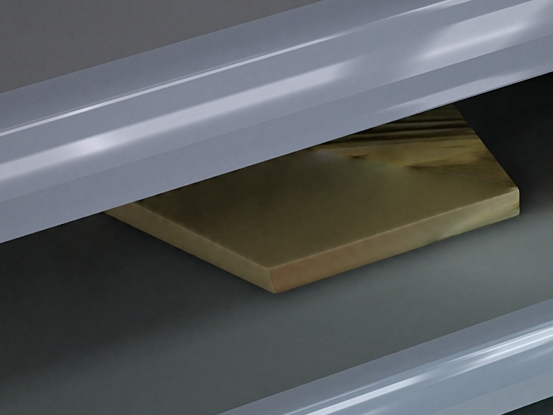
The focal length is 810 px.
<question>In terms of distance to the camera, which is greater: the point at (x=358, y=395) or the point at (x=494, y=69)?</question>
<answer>The point at (x=358, y=395).</answer>
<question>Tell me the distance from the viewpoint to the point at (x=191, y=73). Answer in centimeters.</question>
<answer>37.5 centimetres.</answer>
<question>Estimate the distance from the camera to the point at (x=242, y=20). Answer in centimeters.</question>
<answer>40.4 centimetres.</answer>
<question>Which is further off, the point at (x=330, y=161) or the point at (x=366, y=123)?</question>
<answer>The point at (x=330, y=161).</answer>
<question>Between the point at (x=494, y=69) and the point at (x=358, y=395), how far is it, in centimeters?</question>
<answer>25.1 centimetres.</answer>
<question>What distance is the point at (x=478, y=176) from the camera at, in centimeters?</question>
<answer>63.2 centimetres.</answer>
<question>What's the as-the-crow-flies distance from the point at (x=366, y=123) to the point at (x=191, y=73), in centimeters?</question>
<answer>8.4 centimetres.</answer>
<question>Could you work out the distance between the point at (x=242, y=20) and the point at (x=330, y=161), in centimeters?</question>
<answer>28.5 centimetres.</answer>
